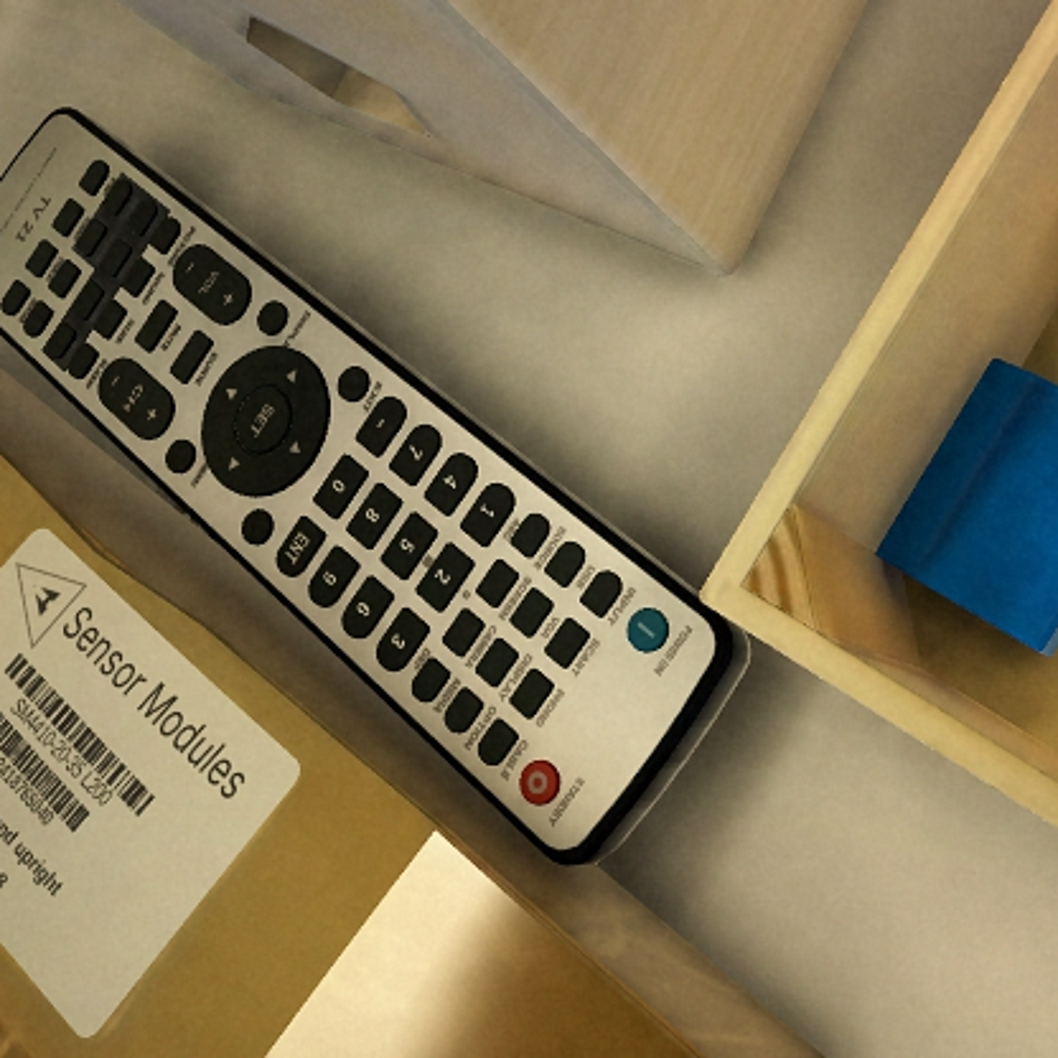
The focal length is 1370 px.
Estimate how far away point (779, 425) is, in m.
0.25
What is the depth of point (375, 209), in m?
0.29
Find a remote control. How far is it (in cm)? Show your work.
Location: (197, 387)
Opposite edges: (253, 577), (421, 375)
Apparent span = √((421 − 253)² + (577 − 375)²) = 263 px
True span ≈ 5.0 cm
Distance = focal length × true span ÷ apparent span = 1370 × 5.0 ÷ 263 = 26.0 cm
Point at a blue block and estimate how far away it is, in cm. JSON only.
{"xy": [1016, 469], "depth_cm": 20.5}
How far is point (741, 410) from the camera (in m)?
0.25
